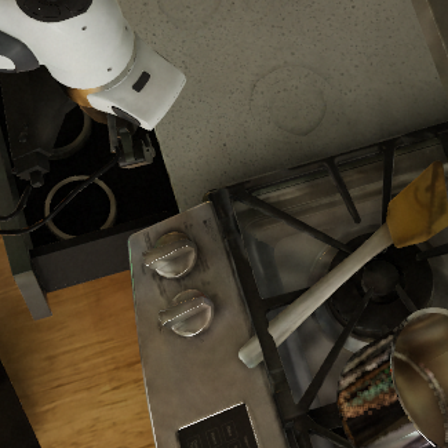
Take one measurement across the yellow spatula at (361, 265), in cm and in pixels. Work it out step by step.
Real size ≈ 25.2 cm
Edges: (275, 343), (446, 189)
Size in the image = √((446 - 275)² + (343 - 189)²) = 230 px
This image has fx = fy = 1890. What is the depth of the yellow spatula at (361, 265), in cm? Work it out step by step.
Distance from the camera = focal length · real size / size in the image = 1890 · 25.2 / 230 = 207.1 cm
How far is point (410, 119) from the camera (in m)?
2.146
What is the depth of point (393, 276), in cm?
205.4
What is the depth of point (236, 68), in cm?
216.9
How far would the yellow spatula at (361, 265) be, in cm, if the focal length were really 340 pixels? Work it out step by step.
Distance from the camera = focal length · real size / size in the image = 340 · 25.2 / 230 = 37.3 cm
